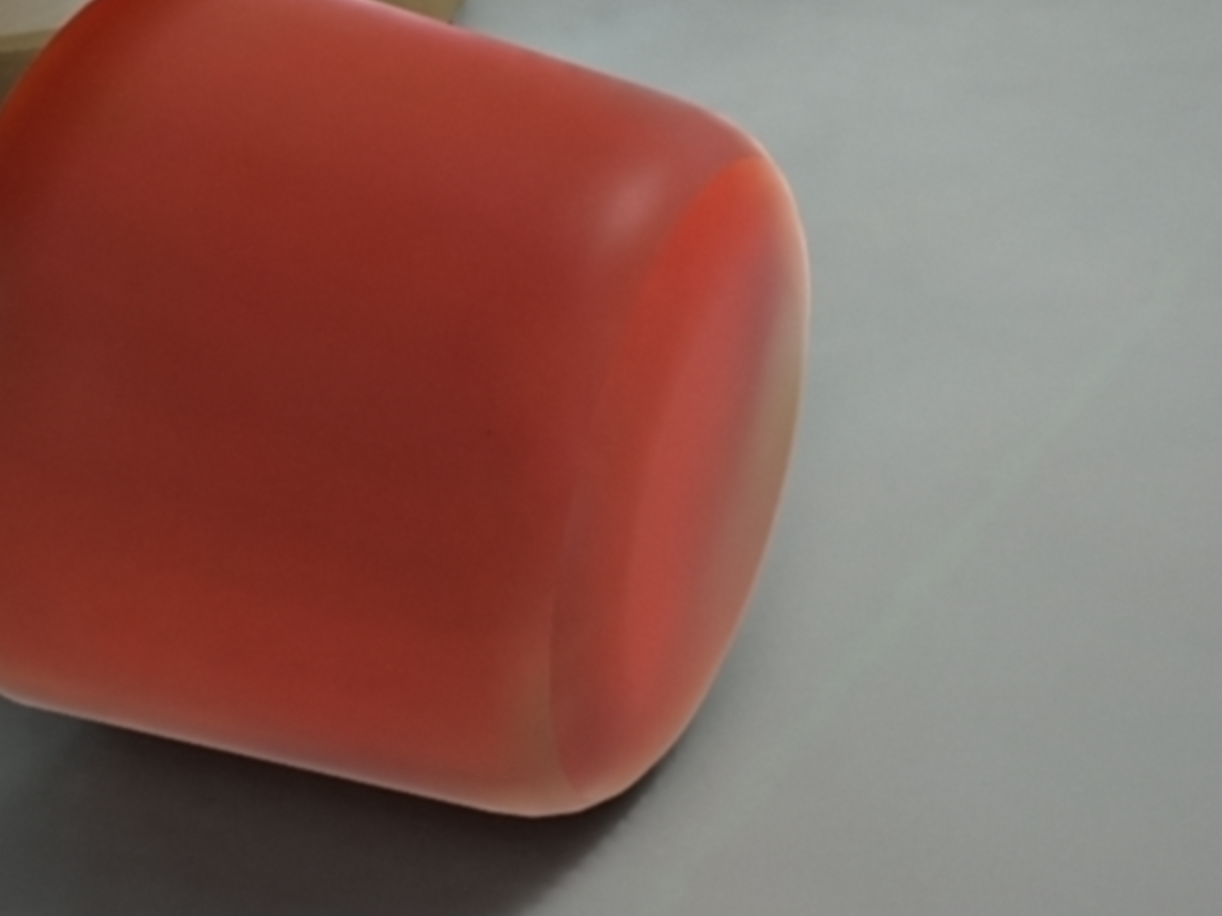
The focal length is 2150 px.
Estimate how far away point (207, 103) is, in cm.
13.8
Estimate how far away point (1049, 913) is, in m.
0.142
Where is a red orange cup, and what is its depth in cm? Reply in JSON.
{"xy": [307, 325], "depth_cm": 13.0}
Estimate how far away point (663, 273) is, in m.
0.132
